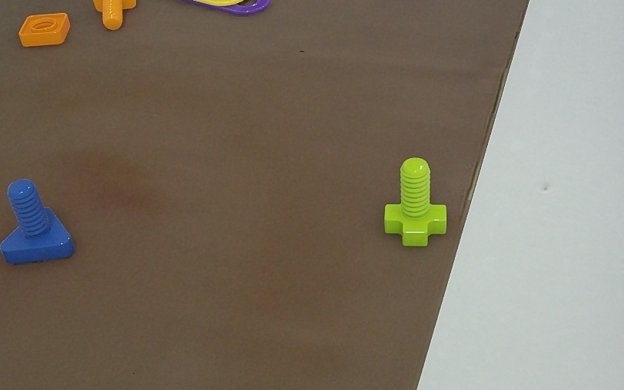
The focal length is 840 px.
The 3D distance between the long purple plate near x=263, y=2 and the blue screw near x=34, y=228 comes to 401 mm.
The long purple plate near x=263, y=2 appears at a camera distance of 898 mm.
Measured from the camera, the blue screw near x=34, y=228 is 604 mm away.
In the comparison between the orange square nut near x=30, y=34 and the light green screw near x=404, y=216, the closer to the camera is the light green screw.
